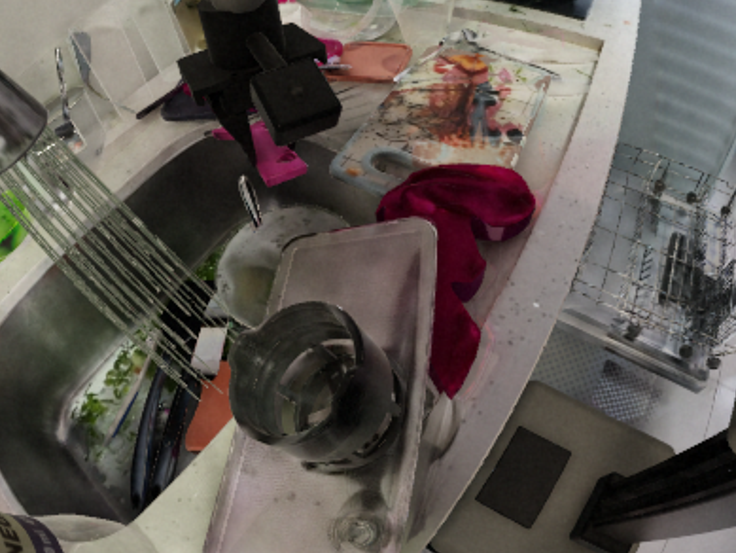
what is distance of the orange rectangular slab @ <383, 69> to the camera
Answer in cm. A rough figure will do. 50 cm
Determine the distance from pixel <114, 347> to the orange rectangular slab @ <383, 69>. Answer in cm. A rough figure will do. 50 cm
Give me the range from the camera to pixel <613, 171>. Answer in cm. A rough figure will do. 120 cm
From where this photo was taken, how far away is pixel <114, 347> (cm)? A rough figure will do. 53 cm
